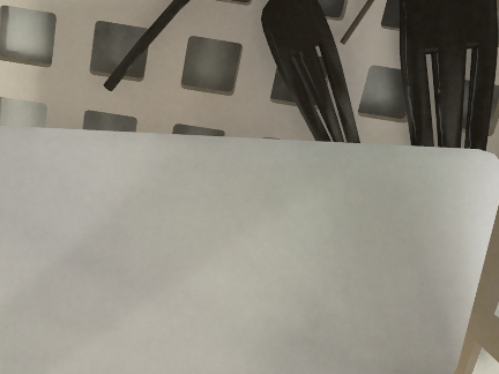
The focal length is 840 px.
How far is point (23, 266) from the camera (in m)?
0.107
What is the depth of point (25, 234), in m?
0.105
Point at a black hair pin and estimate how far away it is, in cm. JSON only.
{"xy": [124, 69], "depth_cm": 12.7}
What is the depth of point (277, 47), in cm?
12.6
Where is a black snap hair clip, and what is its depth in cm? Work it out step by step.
Pixel: (426, 17)
Edges: (401, 75), (495, 75)
Span in the image = 495 - 401 = 94 px
Real span ≈ 1.4 cm
Depth = focal length × real span / span in the image = 840 × 1.4 / 94 = 12.5 cm
